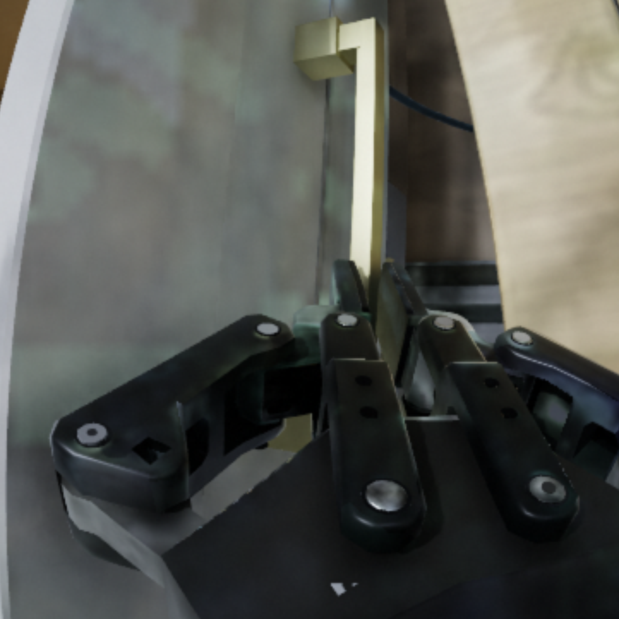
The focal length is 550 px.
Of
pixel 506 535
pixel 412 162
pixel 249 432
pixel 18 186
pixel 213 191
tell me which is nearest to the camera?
pixel 506 535

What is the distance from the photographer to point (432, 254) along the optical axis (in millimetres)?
936

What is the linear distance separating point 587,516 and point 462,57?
0.595 feet

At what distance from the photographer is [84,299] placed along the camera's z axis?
0.106 metres

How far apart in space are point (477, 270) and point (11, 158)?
0.866m

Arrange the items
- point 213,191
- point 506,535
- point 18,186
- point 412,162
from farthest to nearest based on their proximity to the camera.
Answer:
point 412,162 → point 213,191 → point 18,186 → point 506,535

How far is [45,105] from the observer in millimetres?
93

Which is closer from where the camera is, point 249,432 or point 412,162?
point 249,432

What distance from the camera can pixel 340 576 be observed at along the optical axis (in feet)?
0.217

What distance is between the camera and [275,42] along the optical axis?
169mm

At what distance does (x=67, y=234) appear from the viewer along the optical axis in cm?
10.1

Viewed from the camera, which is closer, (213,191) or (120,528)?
(120,528)

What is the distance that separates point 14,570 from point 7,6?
32.5 cm

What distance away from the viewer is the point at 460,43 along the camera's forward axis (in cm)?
19.8

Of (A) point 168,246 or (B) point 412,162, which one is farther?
(B) point 412,162

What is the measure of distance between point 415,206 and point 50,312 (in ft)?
2.988

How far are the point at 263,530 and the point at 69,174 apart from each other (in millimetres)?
76

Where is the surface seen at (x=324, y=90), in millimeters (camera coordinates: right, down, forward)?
(7, -86, 203)

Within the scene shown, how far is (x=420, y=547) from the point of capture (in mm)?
72

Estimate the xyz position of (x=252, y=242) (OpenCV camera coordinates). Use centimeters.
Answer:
(-1.7, -2.0, 16.3)

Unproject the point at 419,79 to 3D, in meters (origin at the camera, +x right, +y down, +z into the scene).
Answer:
(0.215, -0.433, 0.968)

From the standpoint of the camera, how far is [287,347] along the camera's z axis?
0.379 feet
